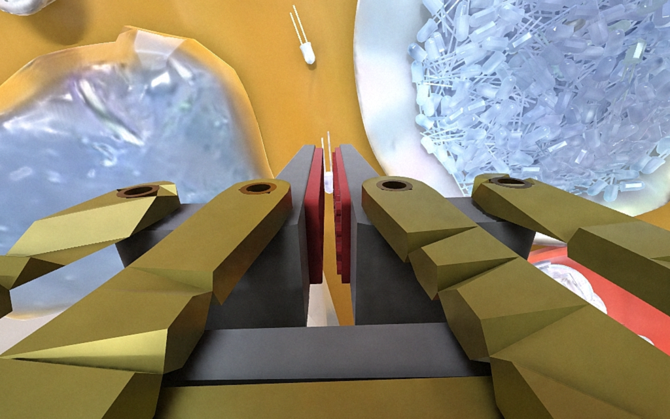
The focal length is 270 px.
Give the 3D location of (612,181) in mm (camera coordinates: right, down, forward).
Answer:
(145, -15, 142)

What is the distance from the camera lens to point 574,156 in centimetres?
12.6

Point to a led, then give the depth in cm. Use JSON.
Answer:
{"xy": [629, 57], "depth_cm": 10.9}

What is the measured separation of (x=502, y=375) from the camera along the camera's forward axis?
1.7cm

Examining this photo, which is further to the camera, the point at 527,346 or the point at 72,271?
the point at 72,271

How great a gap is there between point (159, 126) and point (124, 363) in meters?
0.125

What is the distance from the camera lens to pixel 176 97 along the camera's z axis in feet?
0.374

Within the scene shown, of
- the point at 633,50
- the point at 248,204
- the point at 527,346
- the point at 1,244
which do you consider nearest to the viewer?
the point at 527,346

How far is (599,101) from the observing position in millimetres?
118

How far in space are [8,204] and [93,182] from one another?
4.0 centimetres

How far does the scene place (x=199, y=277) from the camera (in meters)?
0.025

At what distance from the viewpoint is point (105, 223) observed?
0.122ft

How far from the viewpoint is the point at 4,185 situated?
0.121 metres

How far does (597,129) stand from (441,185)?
2.65 inches

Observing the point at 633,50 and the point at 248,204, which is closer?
the point at 248,204

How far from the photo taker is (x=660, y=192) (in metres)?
0.139

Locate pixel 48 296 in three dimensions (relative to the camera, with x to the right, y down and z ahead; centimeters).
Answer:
(-15.5, 4.7, 14.6)

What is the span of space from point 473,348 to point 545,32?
13.8cm
